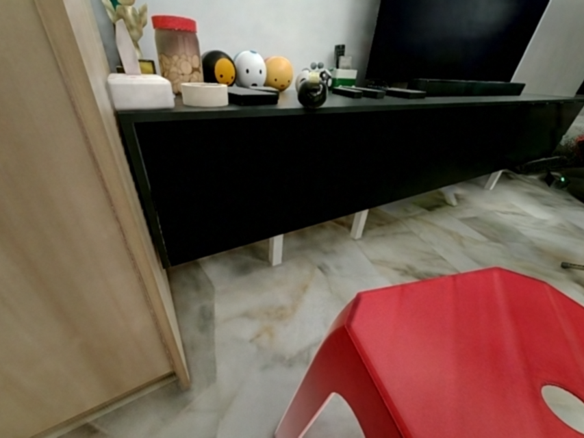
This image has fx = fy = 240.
### The white tape roll located at 205,94 or the white tissue box located at 140,94, farther from camera?
the white tape roll

### Depth estimate for point 5,374, please.
~31.6 cm

### Compute the depth of point 428,219 in camera coordinates.
~132.8 cm

### Is point 7,76 farther from the camera than the black tape dispenser located at 307,94, or is it the other way around?
the black tape dispenser located at 307,94

